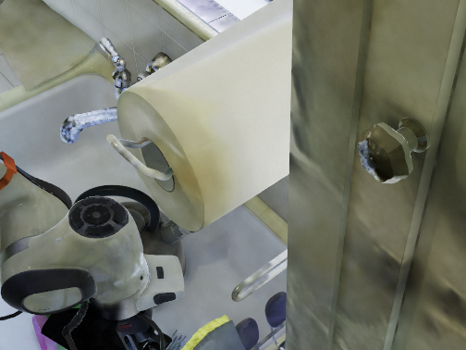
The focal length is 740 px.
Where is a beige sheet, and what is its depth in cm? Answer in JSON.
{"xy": [32, 43], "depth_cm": 151.1}
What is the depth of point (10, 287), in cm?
89.3
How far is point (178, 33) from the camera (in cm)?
119.0
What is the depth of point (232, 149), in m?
0.481
